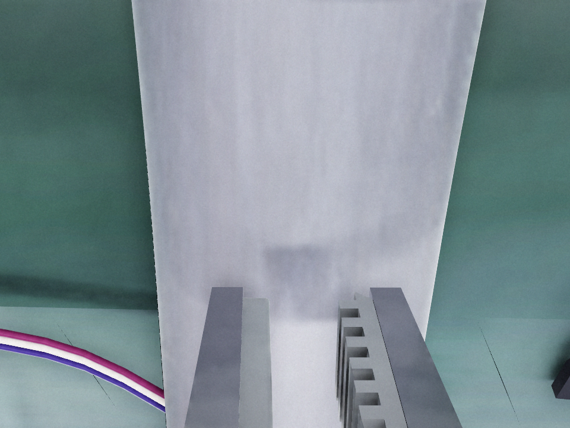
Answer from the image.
Compared with the fingertips, the point at (33,368) sits off to the side by 5.2 cm to the left.
In the wrist camera image, the vertical offset of the point at (431,109) from the gripper's pointing line is 2.5 cm up.
For the fingertips to be even with the point at (431,109), the arm must advance 0.9 cm.
In this image, the depth of the point at (33,368) is roughly 17.5 cm.
